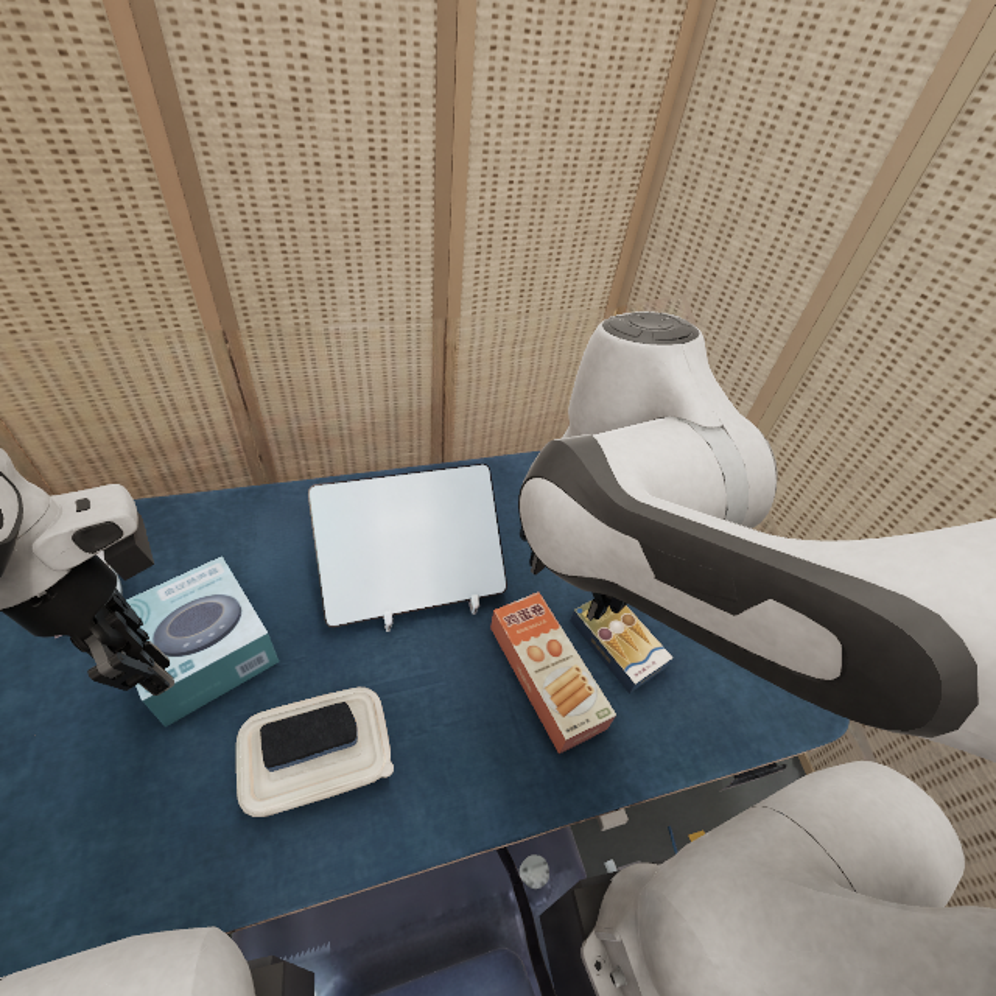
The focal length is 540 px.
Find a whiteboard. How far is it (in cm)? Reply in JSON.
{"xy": [416, 545], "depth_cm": 88.5}
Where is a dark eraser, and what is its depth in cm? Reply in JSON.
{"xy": [336, 735], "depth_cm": 69.2}
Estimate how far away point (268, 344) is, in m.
1.24
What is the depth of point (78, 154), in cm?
90.1
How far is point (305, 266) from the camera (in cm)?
114.1
